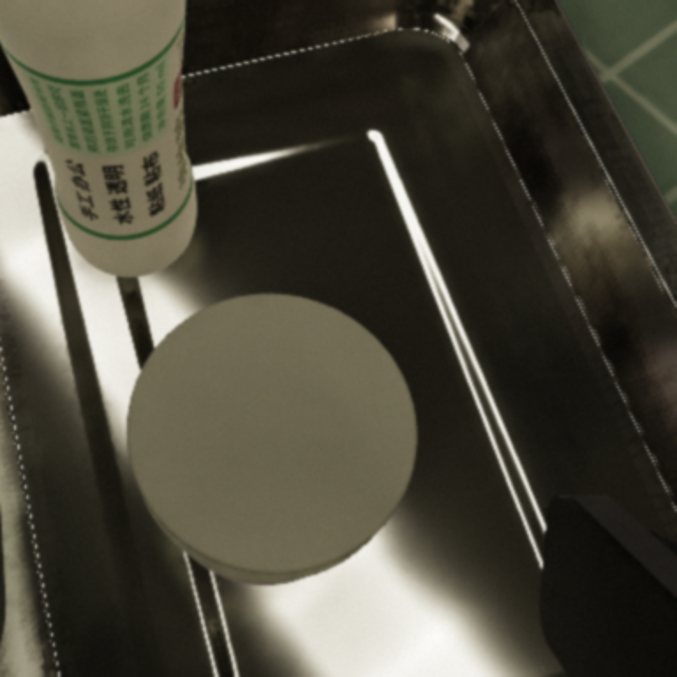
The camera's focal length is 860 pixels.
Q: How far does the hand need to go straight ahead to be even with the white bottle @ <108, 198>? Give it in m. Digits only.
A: 0.070
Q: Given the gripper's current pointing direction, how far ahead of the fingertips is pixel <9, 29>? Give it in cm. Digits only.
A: 3.0
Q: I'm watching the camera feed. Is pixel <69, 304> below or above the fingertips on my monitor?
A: above
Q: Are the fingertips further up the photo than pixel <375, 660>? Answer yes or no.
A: yes
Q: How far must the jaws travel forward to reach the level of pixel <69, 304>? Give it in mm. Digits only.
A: 99
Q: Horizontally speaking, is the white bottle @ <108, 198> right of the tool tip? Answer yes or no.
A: no
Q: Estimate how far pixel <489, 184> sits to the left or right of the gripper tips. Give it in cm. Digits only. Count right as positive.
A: 6.4
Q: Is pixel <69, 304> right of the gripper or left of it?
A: left
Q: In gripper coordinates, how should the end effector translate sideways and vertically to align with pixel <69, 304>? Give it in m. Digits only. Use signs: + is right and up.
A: -0.046, 0.019
